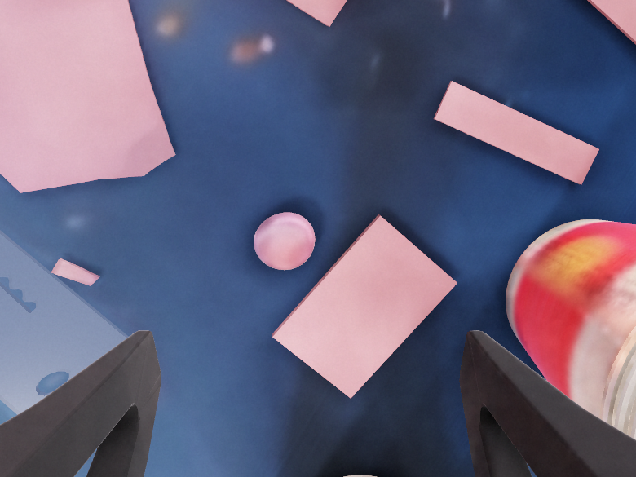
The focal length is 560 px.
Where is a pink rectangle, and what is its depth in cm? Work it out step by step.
Pixel: (342, 303)
Edges: (312, 367), (417, 248)
Apparent size = sqrt((417 - 312)^2 + (367 - 248)^2) = 159 px
Real size ≈ 5.3 cm
Depth = focal length * real size / apparent size = 560 * 5.3 / 159 = 18.7 cm
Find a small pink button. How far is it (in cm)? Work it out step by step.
Pixel: (286, 240)
Edges: (253, 241), (314, 241)
Apparent size = 314 - 253 = 61 px
Real size ≈ 1.9 cm
Depth = focal length * real size / apparent size = 560 * 1.9 / 61 = 17.4 cm
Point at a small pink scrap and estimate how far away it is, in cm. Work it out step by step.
Pixel: (77, 273)
Edges: (55, 265), (95, 281)
Apparent size = sqrt((95 - 55)^2 + (281 - 265)^2) = 43 px
Real size ≈ 1.3 cm
Depth = focal length * real size / apparent size = 560 * 1.3 / 43 = 16.9 cm
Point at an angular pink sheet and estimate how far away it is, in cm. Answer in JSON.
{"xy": [90, 102], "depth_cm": 16.8}
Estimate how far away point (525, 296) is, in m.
0.171
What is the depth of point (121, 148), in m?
0.171
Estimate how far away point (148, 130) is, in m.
0.171
